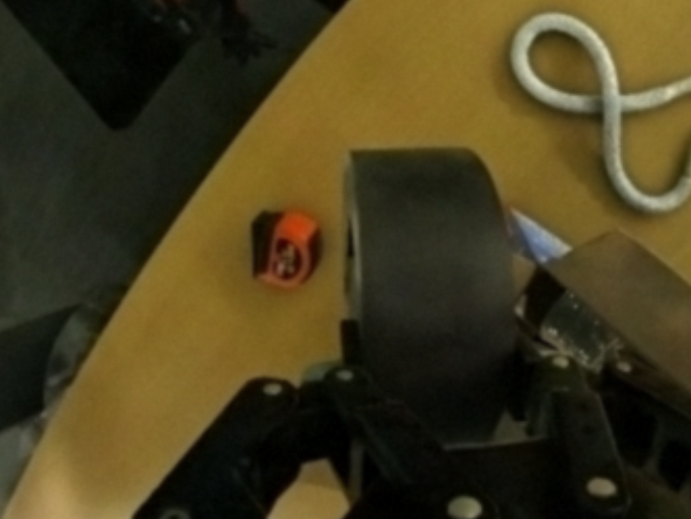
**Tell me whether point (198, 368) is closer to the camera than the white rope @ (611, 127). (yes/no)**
No.

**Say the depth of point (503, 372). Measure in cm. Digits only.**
14.2

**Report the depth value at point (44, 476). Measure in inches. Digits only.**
35.5

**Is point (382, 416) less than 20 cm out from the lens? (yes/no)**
Yes.

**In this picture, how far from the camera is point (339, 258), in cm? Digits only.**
57.7

